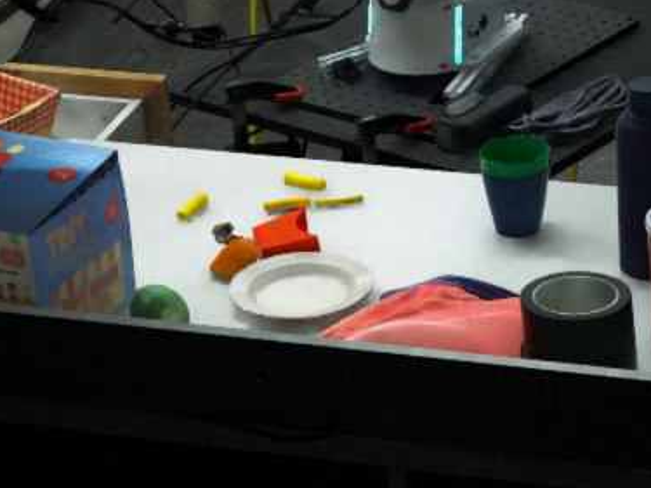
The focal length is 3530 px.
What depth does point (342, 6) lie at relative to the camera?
496.2cm

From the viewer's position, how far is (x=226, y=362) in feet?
11.705

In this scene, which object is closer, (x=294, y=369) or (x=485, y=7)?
(x=294, y=369)

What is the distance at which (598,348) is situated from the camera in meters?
3.551

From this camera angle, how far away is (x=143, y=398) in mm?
3622

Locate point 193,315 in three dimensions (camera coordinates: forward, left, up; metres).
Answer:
(3.826, 0.143, -0.077)

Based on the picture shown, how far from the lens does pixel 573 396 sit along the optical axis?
3.446 metres

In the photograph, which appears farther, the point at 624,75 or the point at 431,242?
the point at 624,75

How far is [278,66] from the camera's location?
4.779 metres

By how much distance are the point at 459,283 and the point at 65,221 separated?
0.432 meters

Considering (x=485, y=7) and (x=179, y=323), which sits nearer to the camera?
(x=179, y=323)

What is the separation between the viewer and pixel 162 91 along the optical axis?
453.0 cm

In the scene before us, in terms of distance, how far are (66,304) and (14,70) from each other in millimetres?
911

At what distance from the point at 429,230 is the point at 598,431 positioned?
0.584 m

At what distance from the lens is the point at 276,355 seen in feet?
11.625

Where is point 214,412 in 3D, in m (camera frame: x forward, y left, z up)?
(3.600, 0.113, -0.172)

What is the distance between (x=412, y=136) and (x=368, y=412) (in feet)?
3.425

